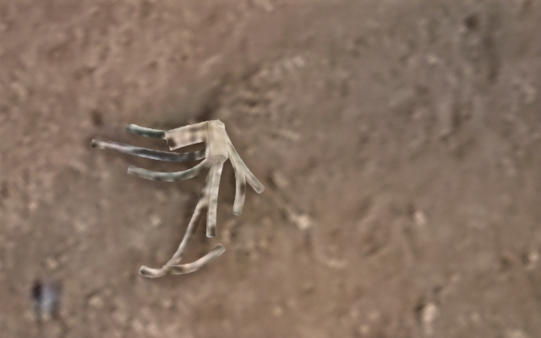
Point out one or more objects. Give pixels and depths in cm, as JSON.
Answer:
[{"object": "dry root tuft", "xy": [179, 137], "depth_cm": 58.5}]

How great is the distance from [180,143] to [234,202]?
2.4 centimetres

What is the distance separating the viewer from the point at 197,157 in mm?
585

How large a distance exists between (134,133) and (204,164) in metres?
0.023

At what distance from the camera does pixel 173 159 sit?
58.6 centimetres

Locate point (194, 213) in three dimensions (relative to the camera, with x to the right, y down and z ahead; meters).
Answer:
(-0.021, 0.012, 0.578)

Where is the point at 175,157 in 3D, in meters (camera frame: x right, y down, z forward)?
(-0.026, -0.003, 0.585)

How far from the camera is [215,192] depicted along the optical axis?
0.580 metres

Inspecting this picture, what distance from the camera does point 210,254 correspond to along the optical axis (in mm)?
571

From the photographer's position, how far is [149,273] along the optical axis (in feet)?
1.872

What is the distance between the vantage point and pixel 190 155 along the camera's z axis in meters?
0.585

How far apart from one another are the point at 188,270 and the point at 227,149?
1.46 inches

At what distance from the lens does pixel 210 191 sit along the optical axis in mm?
580

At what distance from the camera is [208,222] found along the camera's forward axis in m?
0.575

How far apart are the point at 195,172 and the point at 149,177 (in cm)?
1.3
